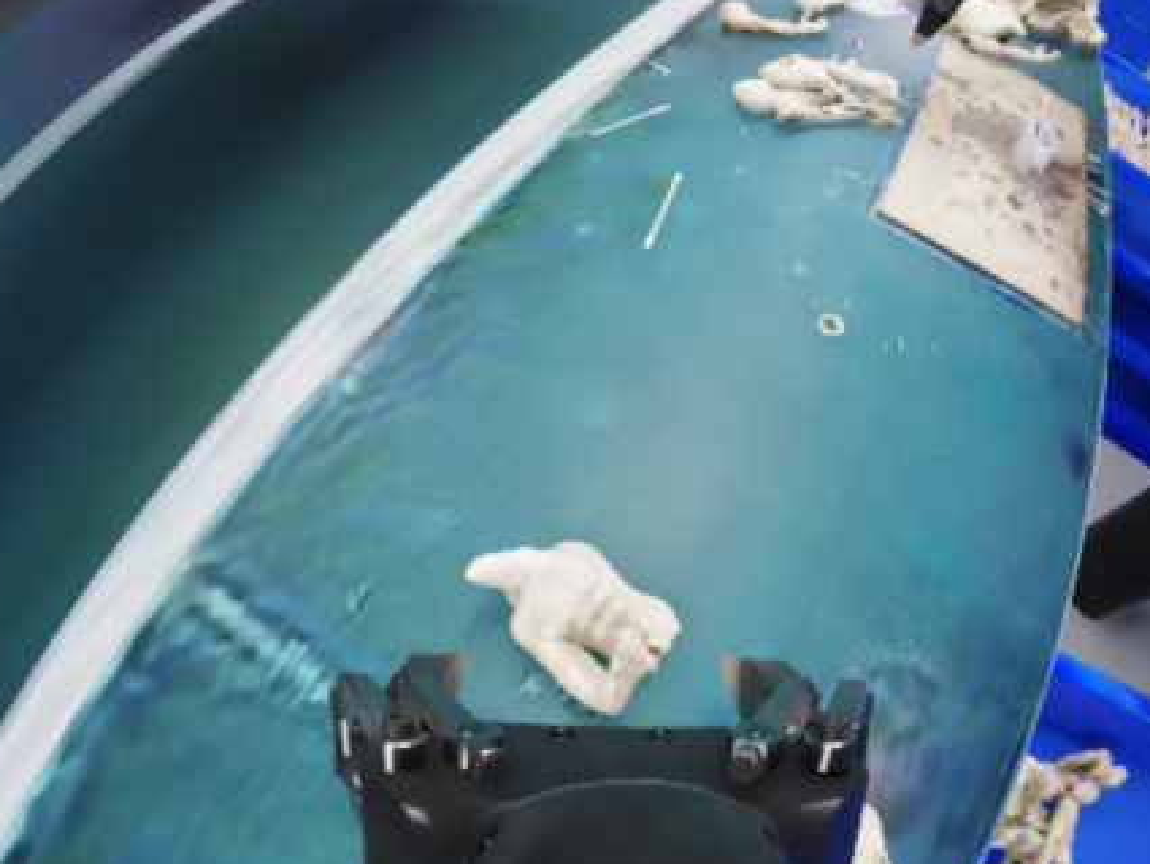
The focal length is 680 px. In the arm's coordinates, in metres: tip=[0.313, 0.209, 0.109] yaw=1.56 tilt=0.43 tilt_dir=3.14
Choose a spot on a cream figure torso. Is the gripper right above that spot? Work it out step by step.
Cream figure torso: pixel (591, 591)
Going straight down, the gripper lands at: (591, 671)
Offset right in the image: about -0.001 m
Offset up in the image: about 0.028 m
Image right, in the arm's axes = (cos(yaw), sin(yaw)) = (cos(1.56), sin(1.56)) = (0.011, 1.000)
Image up, in the arm's axes = (-sin(yaw), cos(yaw)) = (-1.000, 0.011)
Move = offset right * image right + offset up * image up = -0.001 * (0.011, 1.000) + 0.028 * (-1.000, 0.011) = (-0.028, -0.001) m
Goal = tip + move = (0.313, 0.209) + (-0.028, -0.001) = (0.285, 0.208) m
Distance to move = sqrt((-0.028)^2 + (-0.001)^2) = 0.028 m
Lined up (within 0.02 m)? 0.028 >= 0.02, so no
